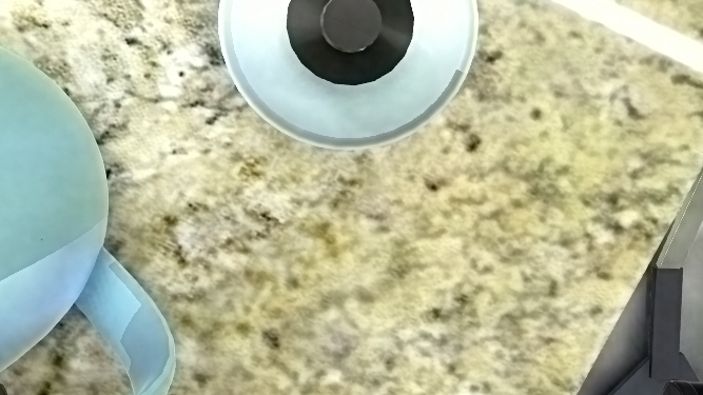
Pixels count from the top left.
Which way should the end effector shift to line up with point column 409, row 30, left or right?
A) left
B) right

B

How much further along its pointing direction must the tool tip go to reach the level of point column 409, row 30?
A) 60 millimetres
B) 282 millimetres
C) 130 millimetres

A

